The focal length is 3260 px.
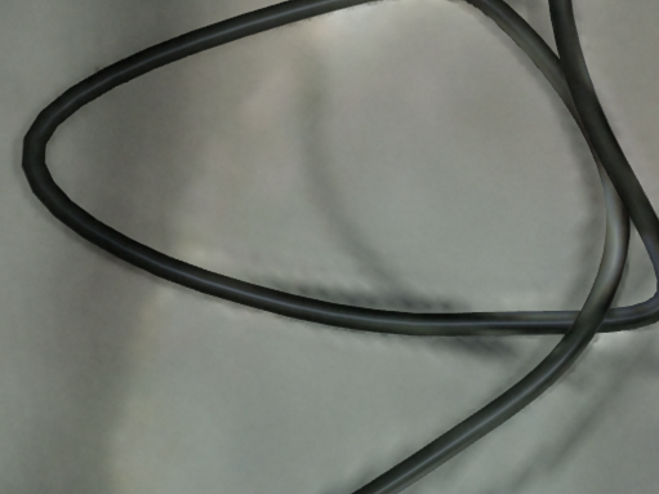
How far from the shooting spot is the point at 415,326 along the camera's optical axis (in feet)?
3.99

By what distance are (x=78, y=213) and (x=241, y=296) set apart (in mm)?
70

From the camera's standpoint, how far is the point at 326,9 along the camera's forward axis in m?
1.27

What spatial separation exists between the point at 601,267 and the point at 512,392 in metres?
0.06

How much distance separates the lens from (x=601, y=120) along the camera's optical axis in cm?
124.4

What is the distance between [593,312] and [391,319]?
75mm

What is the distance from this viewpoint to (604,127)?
1243 mm

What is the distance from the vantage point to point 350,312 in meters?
1.22

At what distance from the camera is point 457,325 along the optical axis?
1216 millimetres

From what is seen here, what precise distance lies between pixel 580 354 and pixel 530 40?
134mm

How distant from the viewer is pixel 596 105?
124.7cm

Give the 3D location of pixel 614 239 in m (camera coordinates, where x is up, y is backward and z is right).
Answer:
(0.003, -1.228, 0.107)

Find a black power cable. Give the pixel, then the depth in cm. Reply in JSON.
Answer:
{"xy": [596, 307], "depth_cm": 121.1}

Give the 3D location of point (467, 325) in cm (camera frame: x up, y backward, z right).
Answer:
(-2.9, -121.6, 5.1)

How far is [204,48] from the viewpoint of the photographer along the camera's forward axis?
4.135 feet
